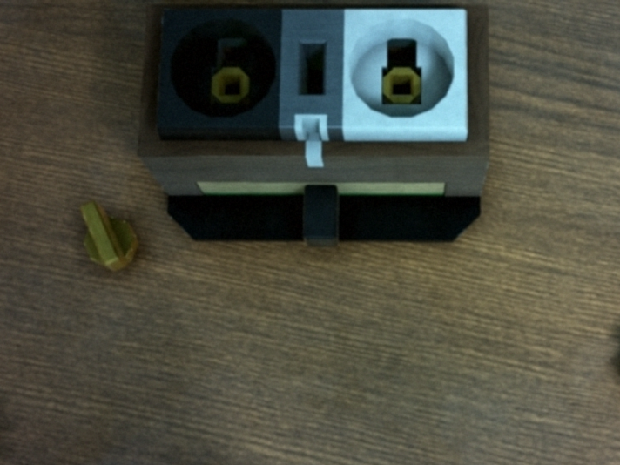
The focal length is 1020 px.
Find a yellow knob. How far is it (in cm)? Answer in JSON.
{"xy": [111, 234], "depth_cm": 42.7}
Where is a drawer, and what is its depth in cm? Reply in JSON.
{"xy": [316, 232], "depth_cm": 42.4}
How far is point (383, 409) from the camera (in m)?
0.43
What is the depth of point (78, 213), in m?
0.45
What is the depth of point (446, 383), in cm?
43.2
